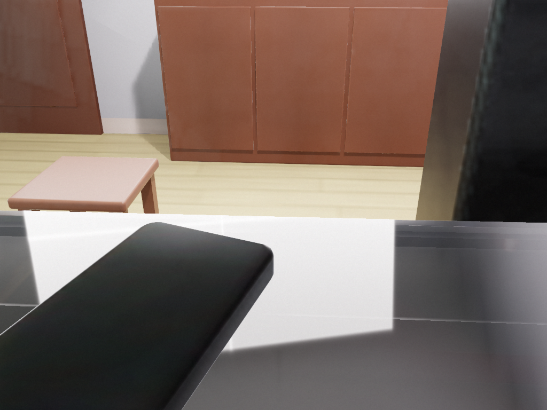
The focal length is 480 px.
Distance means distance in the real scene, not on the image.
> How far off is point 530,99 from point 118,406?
44.0 centimeters
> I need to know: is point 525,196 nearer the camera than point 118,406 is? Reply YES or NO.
NO
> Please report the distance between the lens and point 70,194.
122.5 centimeters
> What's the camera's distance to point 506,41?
42.9 centimeters
